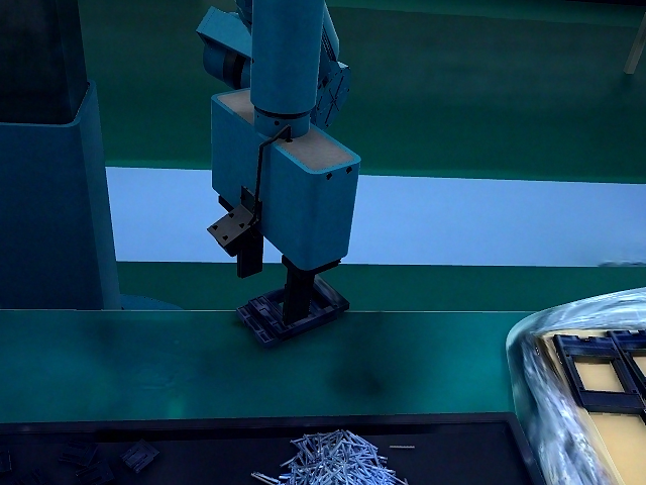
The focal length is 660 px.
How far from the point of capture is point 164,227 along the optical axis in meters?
2.044

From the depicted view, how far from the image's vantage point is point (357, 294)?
1880mm

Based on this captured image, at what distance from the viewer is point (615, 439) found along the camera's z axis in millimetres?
512

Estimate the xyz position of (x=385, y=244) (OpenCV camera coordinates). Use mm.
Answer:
(196, 5, 2089)

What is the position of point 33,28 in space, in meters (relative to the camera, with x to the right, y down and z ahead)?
(-0.309, -0.228, 0.707)

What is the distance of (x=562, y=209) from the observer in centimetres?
236.2

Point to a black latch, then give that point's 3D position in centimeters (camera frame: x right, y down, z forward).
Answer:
[101,471], at (-15.3, 15.8, 45.7)

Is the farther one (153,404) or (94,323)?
(94,323)

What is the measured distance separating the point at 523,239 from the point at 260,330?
1.744 meters

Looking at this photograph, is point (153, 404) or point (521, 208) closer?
point (153, 404)

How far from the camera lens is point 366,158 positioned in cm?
253.0

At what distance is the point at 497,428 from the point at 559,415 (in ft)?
0.159

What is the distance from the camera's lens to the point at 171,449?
1.581 feet

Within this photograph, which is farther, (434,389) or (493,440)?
(434,389)

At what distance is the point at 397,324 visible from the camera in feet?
2.071

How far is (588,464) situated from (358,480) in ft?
0.532

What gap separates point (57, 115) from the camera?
768mm

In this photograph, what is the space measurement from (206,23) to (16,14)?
0.664 feet
